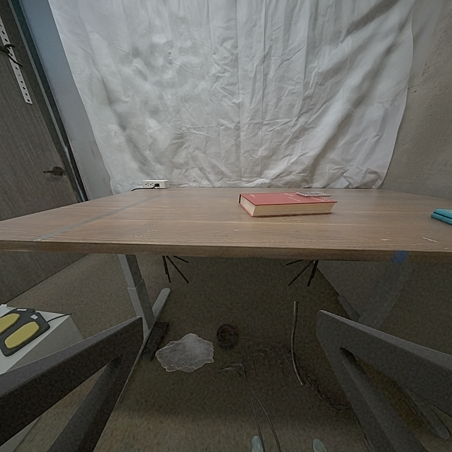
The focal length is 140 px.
Would the red book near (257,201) remain out ahead of the end effector after it moves 10 cm forward? (yes/no)

yes

Would point (16,244) remain out ahead of the end effector after it moves 10 cm forward? (yes/no)

yes

Would point (400,253) remain out ahead of the end effector after it moves 30 cm forward? (yes/no)

no

Would point (248,230) remain out ahead of the end effector after it moves 56 cm forward? (yes/no)

no

